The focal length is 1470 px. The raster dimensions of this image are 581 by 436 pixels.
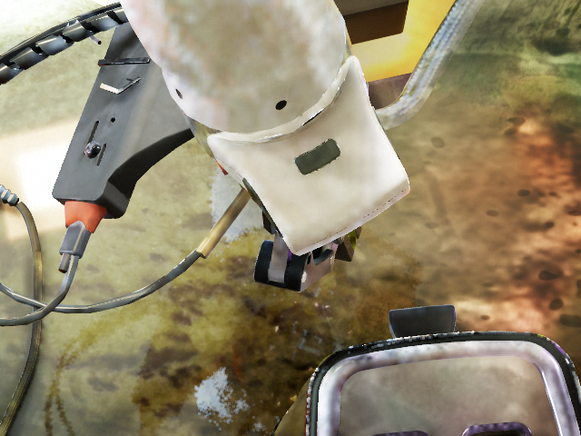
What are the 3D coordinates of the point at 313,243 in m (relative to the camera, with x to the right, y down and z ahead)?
(0.011, 0.012, 0.677)

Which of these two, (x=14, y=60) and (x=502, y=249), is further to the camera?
(x=502, y=249)

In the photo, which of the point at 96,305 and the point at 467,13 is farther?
the point at 467,13

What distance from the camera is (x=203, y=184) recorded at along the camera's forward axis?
97.9 centimetres

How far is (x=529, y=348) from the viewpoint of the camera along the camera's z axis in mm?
749

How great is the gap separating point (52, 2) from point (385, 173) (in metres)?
0.431

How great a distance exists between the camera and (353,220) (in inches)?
26.54

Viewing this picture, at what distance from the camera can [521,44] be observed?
101.7 cm

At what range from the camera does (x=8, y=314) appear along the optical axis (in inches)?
37.24

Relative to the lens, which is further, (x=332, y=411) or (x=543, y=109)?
(x=543, y=109)

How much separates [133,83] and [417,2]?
53.81 inches

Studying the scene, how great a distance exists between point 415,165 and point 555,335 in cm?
14.6

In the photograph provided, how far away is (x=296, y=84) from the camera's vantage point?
65.2 cm

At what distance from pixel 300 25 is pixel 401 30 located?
4.340ft

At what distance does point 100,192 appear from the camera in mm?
722

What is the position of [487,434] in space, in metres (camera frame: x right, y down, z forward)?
(0.101, 0.111, 0.751)

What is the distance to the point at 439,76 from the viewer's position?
100.8 cm
